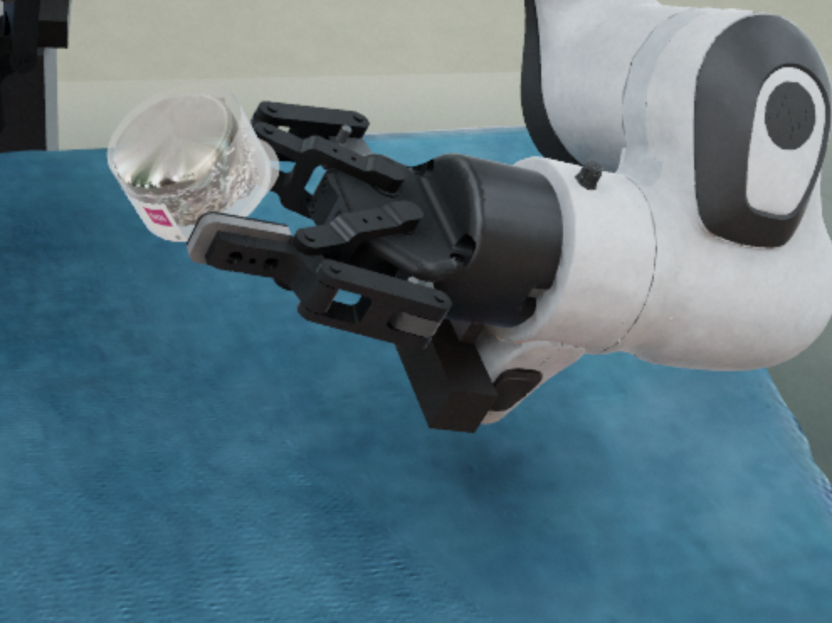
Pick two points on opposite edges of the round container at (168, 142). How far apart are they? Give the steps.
True span ≈ 5.2 cm
Edges: (114, 169), (231, 111)
Span in pixels = √((231 − 114)² + (169 − 111)²) = 131 px
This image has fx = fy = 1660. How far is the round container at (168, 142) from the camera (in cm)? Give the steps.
Distance = focal length × true span ÷ span in pixels = 1660 × 5.2 ÷ 131 = 65.9 cm
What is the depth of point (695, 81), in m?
0.772
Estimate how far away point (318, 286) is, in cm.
66.5
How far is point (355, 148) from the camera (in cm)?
76.5
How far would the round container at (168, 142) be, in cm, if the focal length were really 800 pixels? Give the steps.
Distance = focal length × true span ÷ span in pixels = 800 × 5.2 ÷ 131 = 31.8 cm
